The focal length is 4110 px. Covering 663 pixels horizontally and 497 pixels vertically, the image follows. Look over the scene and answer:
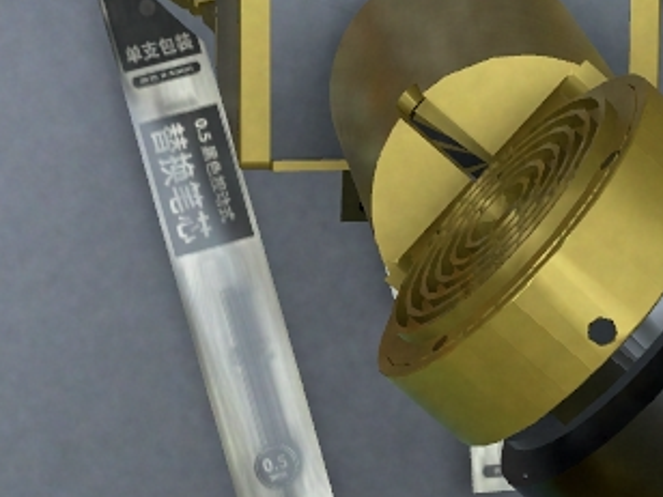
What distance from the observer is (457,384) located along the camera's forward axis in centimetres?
63.2

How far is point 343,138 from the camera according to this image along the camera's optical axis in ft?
2.443

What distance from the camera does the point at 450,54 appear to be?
27.36 inches

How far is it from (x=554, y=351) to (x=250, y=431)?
53.3cm

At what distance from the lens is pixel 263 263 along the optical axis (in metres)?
1.154

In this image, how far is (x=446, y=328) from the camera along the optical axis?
2.080 ft

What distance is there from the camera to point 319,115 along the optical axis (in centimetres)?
79.6

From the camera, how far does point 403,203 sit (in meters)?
0.688

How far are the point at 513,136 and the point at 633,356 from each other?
0.071 m

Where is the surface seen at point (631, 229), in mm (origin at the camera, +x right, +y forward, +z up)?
(45, 623, 3)

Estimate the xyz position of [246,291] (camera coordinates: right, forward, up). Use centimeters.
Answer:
(-2.4, 115.3, -1.2)

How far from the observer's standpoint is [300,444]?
1.152 meters

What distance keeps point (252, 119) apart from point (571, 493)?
0.176 meters

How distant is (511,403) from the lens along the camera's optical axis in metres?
0.631

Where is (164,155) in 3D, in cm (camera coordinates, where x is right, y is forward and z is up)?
(-4.7, 115.1, 2.6)
